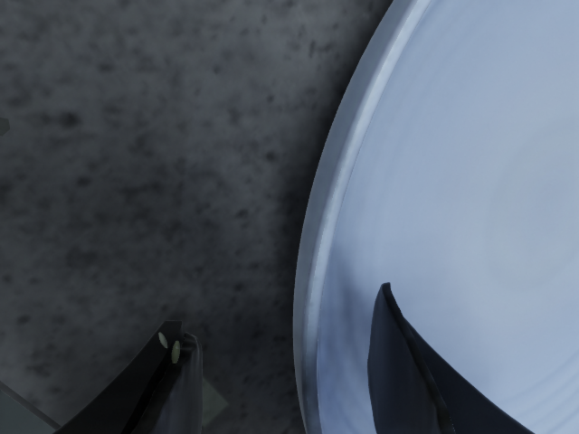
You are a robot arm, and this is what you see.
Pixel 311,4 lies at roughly 5.0 inches from the camera.
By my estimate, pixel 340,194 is 4.1 inches from the camera.
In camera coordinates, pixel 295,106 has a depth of 5.2 inches.
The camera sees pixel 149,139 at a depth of 4.6 inches.
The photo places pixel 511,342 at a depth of 8.0 inches.
